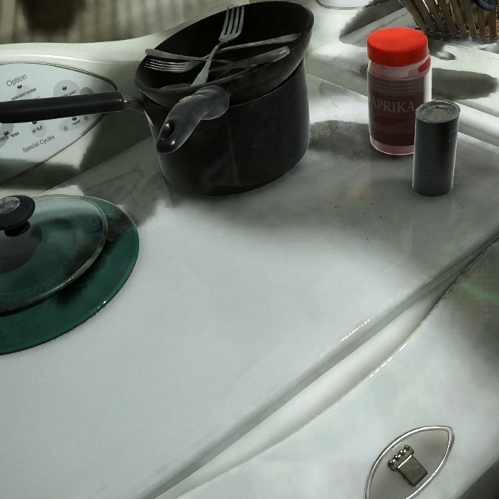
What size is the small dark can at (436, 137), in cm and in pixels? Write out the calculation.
Physical span ≈ 9.7 cm
Endpoints: (434, 196), (438, 100)
Apparent span = √((438 - 434)² + (196 - 100)²) = 96 px
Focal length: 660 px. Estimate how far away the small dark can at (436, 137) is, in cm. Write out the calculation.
Distance from the camera = focal length · physical span / apparent span = 660 · 9.7 / 96 = 66.7 cm
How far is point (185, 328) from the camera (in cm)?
59.7
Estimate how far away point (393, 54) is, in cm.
67.6
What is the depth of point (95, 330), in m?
0.613
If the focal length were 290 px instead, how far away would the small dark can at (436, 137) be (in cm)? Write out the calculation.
Distance from the camera = focal length · physical span / apparent span = 290 · 9.7 / 96 = 29.3 cm
